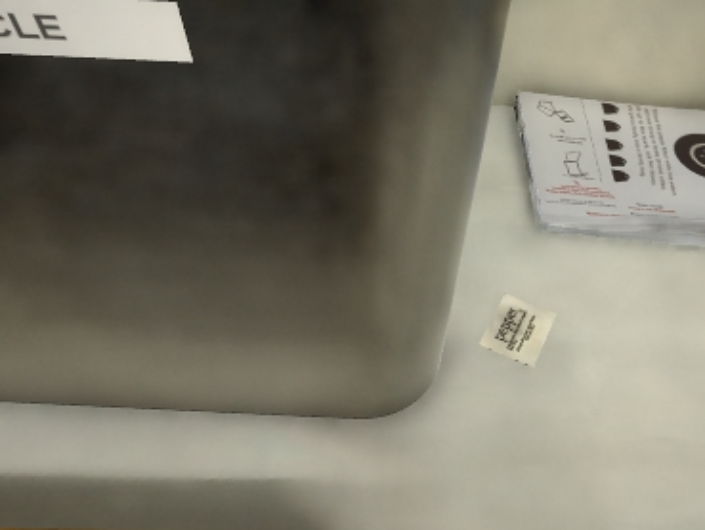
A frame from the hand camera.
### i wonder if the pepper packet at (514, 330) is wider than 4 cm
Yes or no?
no

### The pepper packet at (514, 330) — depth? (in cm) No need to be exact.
28 cm

